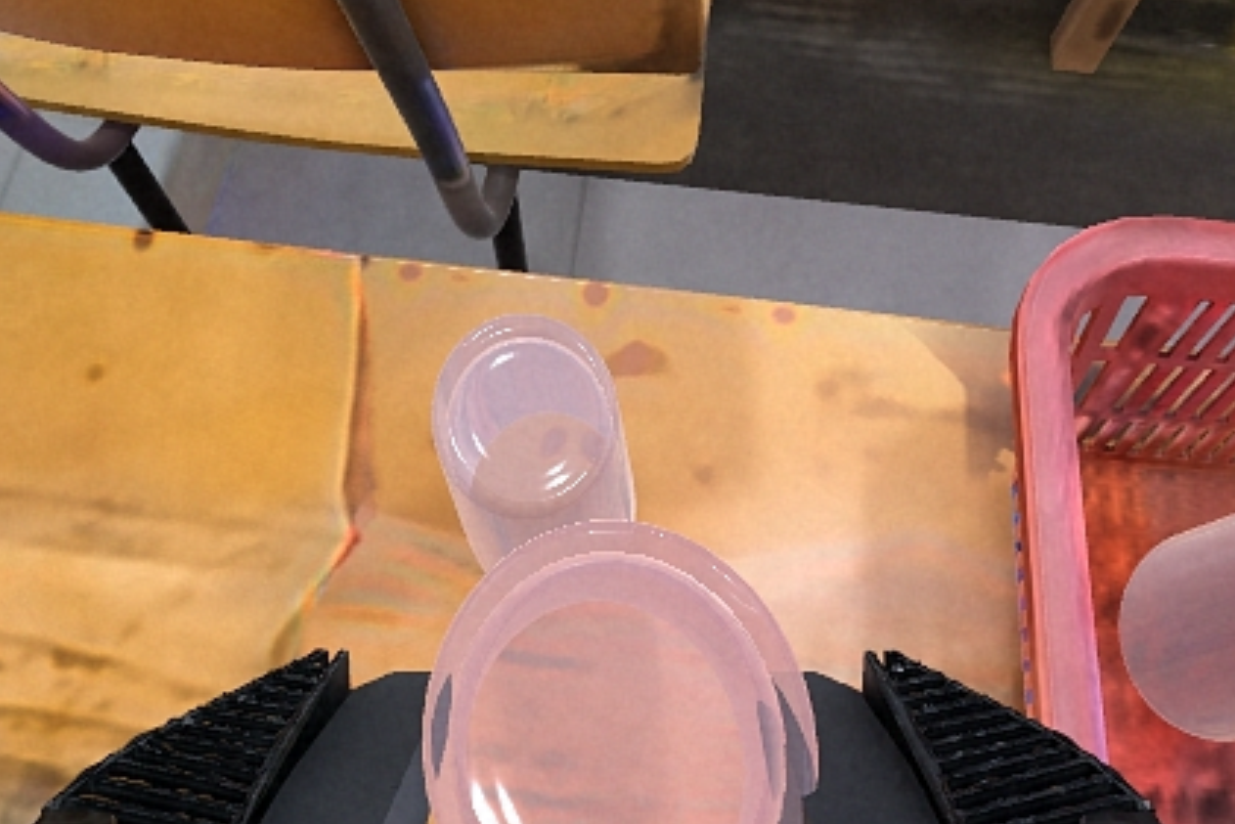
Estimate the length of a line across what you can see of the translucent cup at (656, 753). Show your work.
Actual span: about 4.8 cm
Edge pixels: (423, 753), (817, 753)
Span in the image = 817 - 423 = 394 px
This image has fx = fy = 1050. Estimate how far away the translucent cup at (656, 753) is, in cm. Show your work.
Depth = focal length * actual span / span in the image = 1050 * 4.8 / 394 = 12.8 cm
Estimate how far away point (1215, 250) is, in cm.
26.3
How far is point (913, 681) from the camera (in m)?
0.146
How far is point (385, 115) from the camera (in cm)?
60.5
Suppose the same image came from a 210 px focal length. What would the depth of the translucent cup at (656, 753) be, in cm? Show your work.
Depth = focal length * actual span / span in the image = 210 * 4.8 / 394 = 2.6 cm
